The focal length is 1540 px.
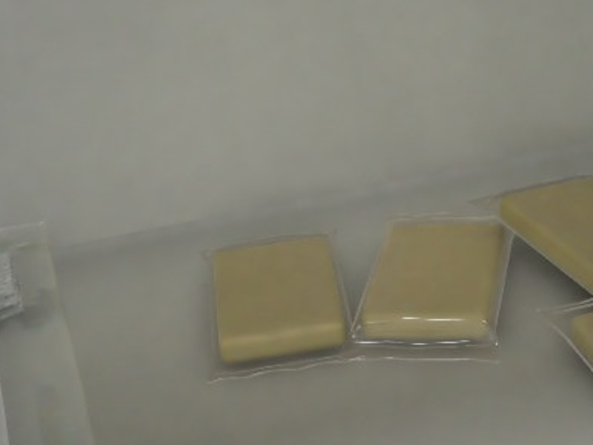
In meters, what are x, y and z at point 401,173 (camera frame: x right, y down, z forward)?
(0.034, -0.016, 0.498)

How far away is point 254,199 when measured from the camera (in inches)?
19.38

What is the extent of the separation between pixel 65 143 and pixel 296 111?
0.236ft

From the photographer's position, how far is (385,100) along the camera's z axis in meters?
0.486

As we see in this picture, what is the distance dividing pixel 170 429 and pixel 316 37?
0.144 metres

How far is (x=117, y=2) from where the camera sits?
457mm

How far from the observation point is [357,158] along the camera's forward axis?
0.493 meters

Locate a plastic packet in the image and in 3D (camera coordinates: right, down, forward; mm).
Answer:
(446, 295), at (40, 19, 407)

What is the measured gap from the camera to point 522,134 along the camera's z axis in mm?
500

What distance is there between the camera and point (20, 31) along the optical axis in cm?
45.6

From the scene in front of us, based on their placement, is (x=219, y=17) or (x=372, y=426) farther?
(x=219, y=17)

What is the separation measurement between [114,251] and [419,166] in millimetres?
102

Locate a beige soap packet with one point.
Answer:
(267, 283)

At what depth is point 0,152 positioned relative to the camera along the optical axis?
0.471 metres

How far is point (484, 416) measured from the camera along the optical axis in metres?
0.372

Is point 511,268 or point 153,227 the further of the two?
point 153,227

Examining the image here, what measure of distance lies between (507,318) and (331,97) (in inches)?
4.17

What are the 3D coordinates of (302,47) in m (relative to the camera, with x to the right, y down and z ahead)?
(0.002, -0.054, 0.474)

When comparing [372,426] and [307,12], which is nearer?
[372,426]
